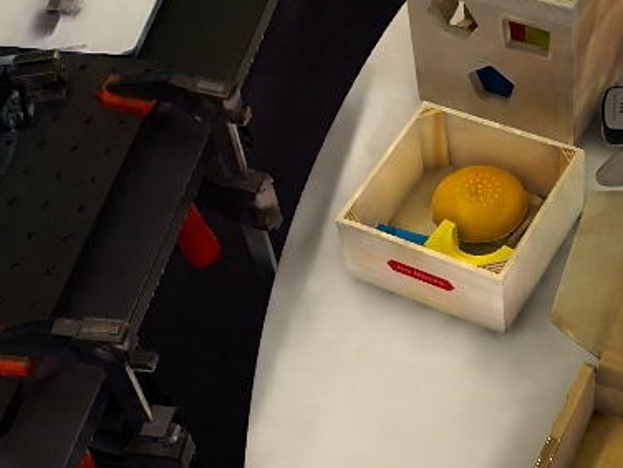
Quick one: depth of the toy bun near [487, 209]?
[A] 92.3 cm [B] 149.9 cm [C] 56.8 cm [D] 35.0 cm

A

Distance of pixel [340, 336] from the lens?
[A] 47.7 cm [B] 90.9 cm

B

From the camera, how far is the small wooden box near [537, 163]?
[A] 138.4 cm [B] 93.6 cm [C] 204.6 cm

B

Distance between the toy bun near [487, 209] and pixel [453, 85] please
[A] 13.8 cm [B] 6.9 cm

A

Report the depth value at pixel [400, 251].
[A] 136.1 cm [B] 88.1 cm

B

As seen in the photo, which lies farther from the camera: pixel [484, 374] or pixel [279, 249]?
[A] pixel [484, 374] [B] pixel [279, 249]

B

Looking at this photo, what's the depth of pixel [189, 277]?
[A] 195.9 cm [B] 280.9 cm

A

camera to pixel [453, 85] distance pls
[A] 178.9 cm [B] 101.5 cm

B

